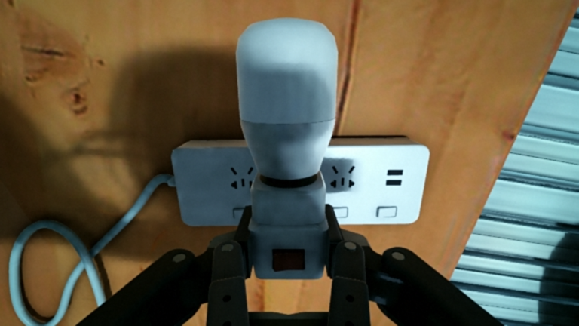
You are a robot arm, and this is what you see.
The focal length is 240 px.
Q: How far off is the white bulb holder at pixel <286, 226> from pixel <304, 313>? Roughly is fine.
A: approx. 4 cm
Q: is the camera less than 5 cm away from pixel <304, 313>
Yes or no?
A: no
Q: Measure pixel <562, 176> to pixel <311, 95>, straight line. Roughly is fine.
A: approx. 29 cm
Q: What's the distance from my viewpoint to the white bulb holder at pixel <286, 226>? Roughly is fine.
A: approx. 12 cm
Q: Tell me how far into the scene pixel <225, 160> sits, measured from the camera. Roughly is fine.
A: approx. 19 cm
